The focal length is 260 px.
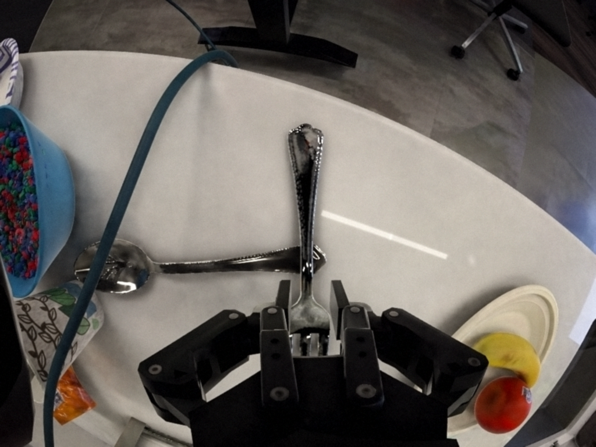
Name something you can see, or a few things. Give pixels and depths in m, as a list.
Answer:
- power cord [129,180]: 0.131 m
- silver fork [307,155]: 0.181 m
- office chair [499,13]: 0.720 m
- red fruit [497,410]: 0.181 m
- blue bowl [63,206]: 0.162 m

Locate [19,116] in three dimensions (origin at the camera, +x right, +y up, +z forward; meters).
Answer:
(-0.214, 0.082, 0.108)

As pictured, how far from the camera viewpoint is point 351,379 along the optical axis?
0.237 feet

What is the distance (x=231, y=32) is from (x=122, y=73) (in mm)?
835

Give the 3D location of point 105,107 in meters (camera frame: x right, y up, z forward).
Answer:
(-0.172, 0.103, 0.175)

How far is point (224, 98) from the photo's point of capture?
17.7 centimetres

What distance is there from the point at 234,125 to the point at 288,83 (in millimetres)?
51

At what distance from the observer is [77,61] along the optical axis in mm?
163

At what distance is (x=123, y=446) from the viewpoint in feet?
0.623

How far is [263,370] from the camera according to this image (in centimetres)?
7.6

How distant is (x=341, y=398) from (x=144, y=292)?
204mm

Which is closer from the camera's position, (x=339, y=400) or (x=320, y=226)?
(x=339, y=400)

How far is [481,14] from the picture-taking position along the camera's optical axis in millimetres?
873

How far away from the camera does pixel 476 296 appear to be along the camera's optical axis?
0.688ft

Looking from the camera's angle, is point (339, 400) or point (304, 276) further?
point (304, 276)

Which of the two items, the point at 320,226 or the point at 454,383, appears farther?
the point at 320,226

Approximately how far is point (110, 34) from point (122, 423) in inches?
63.57

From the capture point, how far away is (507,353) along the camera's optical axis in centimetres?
18.5
